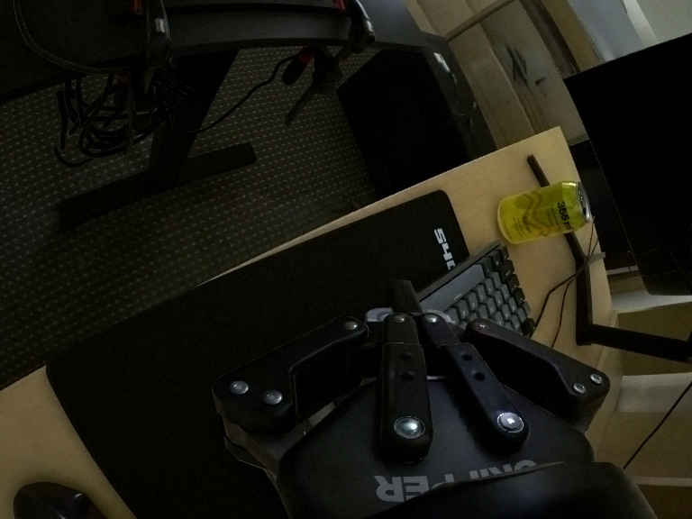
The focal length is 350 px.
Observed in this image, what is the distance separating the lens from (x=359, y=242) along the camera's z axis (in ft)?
0.96

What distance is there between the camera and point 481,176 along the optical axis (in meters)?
0.44

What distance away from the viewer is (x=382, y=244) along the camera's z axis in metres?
0.31

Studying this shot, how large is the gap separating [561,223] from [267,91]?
111.7 centimetres

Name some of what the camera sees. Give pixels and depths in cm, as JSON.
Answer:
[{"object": "yellow drink can", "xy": [556, 202], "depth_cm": 36.2}]

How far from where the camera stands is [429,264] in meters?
0.34

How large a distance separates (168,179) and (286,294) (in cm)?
73.4

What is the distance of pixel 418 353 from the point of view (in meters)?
0.10

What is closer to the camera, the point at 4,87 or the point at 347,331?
the point at 347,331

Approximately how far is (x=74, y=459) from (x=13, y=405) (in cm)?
5.1

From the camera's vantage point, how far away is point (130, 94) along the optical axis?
0.891 ft

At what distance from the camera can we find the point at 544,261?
526mm

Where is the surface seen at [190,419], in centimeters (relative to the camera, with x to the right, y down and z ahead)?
(-10.0, 10.3, 19.0)

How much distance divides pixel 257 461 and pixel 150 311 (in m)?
0.14

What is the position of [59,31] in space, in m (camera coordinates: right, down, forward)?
(-0.254, -0.202, 0.181)

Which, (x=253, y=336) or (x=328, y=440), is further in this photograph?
(x=253, y=336)

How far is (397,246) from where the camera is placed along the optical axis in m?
0.32

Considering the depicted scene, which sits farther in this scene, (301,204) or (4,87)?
(301,204)
